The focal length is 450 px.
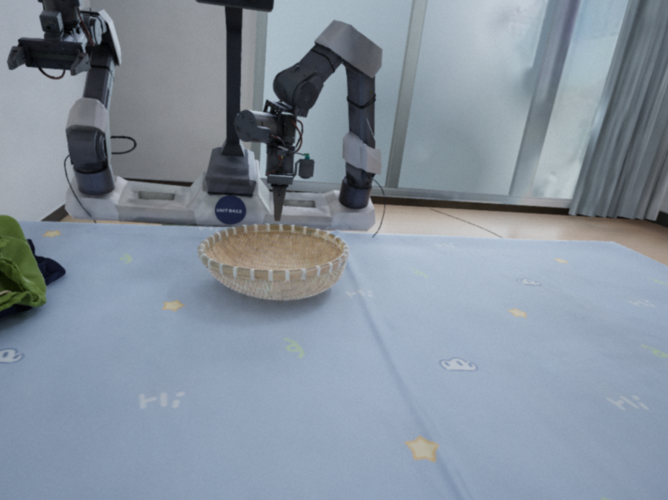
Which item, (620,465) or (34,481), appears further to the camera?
(620,465)

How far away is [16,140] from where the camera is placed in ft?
6.291

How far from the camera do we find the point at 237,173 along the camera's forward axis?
1173mm

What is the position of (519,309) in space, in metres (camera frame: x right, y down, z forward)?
(0.355, 0.114, 0.864)

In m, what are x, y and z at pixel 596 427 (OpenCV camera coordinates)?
(0.324, 0.220, 0.559)

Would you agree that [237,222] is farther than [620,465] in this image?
Yes

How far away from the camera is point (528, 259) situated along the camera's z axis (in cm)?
115.5

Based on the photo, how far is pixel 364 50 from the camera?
35.36 inches

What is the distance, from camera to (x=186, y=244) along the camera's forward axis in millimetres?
1011

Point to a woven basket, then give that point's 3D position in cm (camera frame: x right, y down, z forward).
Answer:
(322, 273), at (-2.0, 3.8, 74.2)

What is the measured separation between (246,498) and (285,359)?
0.228 metres

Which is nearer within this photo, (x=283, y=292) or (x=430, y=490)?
(x=430, y=490)

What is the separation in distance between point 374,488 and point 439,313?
0.423 meters

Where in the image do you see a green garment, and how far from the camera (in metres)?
(10,246), 0.709 metres

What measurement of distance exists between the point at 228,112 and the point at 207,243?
49.2cm

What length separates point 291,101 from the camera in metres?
0.848

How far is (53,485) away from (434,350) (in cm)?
50.1

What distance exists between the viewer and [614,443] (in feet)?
1.755

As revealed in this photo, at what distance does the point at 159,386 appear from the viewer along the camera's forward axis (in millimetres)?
548
